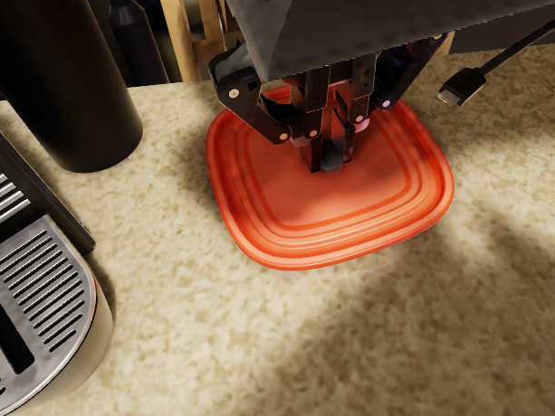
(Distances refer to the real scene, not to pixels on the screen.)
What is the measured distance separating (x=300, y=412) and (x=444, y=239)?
0.135m

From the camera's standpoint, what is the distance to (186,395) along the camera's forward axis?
8.54 inches

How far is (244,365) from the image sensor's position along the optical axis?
224 millimetres

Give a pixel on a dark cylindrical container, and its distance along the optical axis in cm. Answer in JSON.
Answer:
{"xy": [148, 71], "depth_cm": 61.9}

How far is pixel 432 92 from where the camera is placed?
33.7cm

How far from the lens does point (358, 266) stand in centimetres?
25.3

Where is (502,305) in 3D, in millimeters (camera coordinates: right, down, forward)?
(127, 55, 233)

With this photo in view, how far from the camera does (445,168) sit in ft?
0.921

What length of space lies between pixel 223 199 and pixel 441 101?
19.3cm

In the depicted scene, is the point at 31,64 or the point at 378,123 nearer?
the point at 31,64

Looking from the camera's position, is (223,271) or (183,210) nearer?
(223,271)

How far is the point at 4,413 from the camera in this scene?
16.2cm

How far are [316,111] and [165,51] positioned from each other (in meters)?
0.986

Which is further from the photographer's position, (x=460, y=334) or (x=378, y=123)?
(x=378, y=123)

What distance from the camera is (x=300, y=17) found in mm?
94

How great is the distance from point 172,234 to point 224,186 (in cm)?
4.9

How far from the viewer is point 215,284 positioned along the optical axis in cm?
25.2

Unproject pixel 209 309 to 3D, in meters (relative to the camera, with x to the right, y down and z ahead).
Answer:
(-0.040, 0.060, 0.243)
